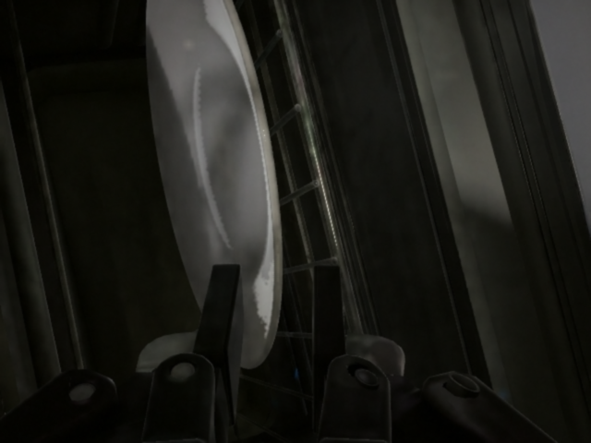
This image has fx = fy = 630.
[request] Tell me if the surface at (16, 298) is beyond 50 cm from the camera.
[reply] No.
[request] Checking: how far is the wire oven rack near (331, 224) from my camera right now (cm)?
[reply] Roughly 19.0 cm from the viewpoint.
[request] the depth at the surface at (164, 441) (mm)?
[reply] I'd say 102 mm.
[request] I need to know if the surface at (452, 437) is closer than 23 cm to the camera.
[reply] Yes.
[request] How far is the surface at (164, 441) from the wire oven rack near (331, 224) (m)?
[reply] Approximately 0.100 m.
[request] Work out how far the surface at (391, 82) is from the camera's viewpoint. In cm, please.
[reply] Around 22.1 cm.
